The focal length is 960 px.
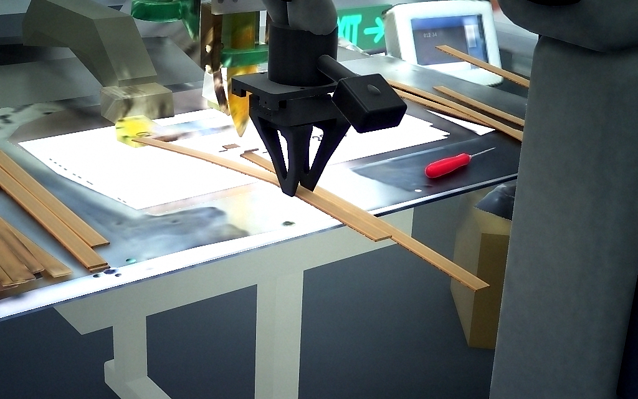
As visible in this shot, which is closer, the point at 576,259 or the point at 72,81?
the point at 576,259

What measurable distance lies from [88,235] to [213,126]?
12.79 inches

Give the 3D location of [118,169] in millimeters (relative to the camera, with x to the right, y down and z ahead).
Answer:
(-211, -32, 1011)

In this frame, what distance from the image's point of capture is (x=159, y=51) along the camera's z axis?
1526 mm

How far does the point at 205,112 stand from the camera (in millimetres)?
1219

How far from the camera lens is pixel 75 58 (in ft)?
4.774

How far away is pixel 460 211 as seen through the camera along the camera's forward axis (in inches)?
107.85

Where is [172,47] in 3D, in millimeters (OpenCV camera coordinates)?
(-239, -248, 1558)

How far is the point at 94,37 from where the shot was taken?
1.209m

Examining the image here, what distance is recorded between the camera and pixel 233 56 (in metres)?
1.007

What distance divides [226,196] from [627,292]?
49.6cm

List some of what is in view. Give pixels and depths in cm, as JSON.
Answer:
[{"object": "brown stick", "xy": [506, 129], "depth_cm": 119.3}]

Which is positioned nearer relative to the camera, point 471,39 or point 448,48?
point 448,48

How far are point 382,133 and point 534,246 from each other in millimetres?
606

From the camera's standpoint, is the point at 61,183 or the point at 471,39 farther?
the point at 471,39

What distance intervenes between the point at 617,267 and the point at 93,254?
0.447 metres

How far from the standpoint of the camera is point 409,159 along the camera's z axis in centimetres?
108.7

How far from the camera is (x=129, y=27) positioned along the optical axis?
122.4cm
